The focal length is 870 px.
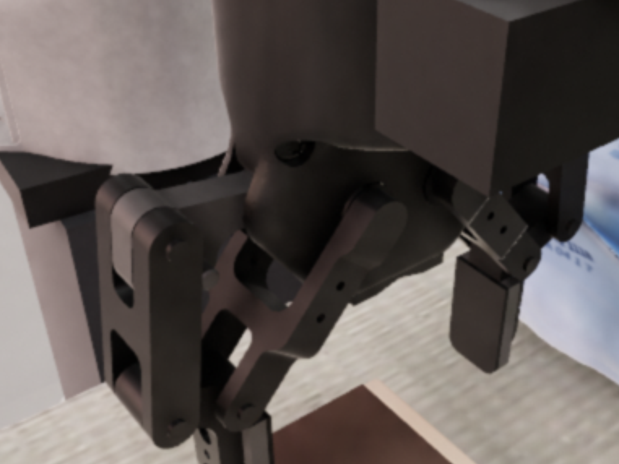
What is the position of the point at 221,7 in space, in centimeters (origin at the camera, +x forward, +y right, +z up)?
(17.9, -1.7, 4.5)

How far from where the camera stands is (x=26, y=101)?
457 mm

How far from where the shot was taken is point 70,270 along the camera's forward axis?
0.480 m

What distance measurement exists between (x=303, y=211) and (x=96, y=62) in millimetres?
277

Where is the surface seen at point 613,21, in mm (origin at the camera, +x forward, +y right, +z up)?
(117, 42, 29)

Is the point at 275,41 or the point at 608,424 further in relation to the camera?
the point at 608,424

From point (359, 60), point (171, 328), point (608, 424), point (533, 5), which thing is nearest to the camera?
point (533, 5)

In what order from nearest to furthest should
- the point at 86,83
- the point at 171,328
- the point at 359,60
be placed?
the point at 359,60 < the point at 171,328 < the point at 86,83

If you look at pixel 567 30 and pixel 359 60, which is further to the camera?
pixel 359 60

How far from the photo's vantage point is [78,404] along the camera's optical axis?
350mm

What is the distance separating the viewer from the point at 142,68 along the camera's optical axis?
17.46 inches

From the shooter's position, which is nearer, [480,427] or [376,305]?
[480,427]

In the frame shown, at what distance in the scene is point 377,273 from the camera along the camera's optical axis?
0.722ft

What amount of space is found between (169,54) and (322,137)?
288mm

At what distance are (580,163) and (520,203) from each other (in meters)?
0.025

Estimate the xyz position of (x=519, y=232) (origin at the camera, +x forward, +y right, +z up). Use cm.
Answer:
(24.0, 5.9, 0.0)

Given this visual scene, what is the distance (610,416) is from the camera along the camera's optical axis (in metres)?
0.335

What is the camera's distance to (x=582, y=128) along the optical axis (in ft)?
0.409

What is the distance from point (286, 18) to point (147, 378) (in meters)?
0.082

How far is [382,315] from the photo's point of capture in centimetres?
38.9

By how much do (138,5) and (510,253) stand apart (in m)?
0.253

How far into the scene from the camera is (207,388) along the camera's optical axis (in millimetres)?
208

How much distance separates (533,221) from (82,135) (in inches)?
10.68
